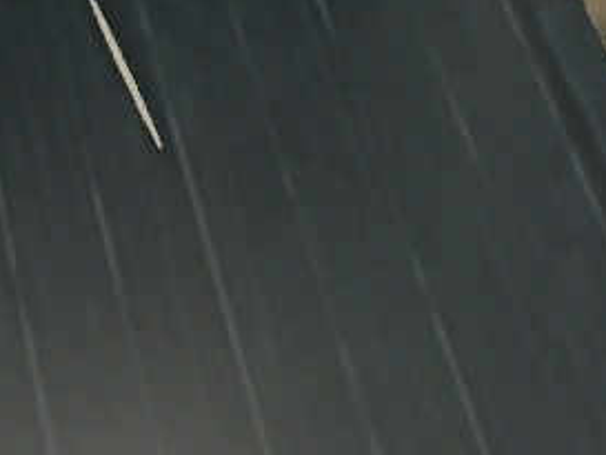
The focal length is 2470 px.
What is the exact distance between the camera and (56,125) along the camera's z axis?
44.0cm

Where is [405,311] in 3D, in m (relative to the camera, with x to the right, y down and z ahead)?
(0.017, 0.014, 0.401)

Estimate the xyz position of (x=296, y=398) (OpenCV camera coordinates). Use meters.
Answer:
(-0.001, 0.027, 0.391)

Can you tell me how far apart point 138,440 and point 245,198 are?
53mm

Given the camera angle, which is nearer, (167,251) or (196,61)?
(167,251)

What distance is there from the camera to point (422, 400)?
0.388 meters

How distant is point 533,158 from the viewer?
42.2cm

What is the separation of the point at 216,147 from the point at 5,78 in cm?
4.4

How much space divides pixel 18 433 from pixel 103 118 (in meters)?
0.071

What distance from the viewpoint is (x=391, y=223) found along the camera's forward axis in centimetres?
41.5

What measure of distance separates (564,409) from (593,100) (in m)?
0.069

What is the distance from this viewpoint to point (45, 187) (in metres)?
0.430

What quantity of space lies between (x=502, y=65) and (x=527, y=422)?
0.081 meters

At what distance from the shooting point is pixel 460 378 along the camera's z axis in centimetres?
39.1

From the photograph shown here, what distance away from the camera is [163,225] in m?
0.421

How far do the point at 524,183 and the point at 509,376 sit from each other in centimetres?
4.3

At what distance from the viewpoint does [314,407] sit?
0.390m

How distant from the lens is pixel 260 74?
17.47 inches

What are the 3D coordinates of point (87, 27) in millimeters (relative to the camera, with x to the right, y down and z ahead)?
(-39, -37, 457)
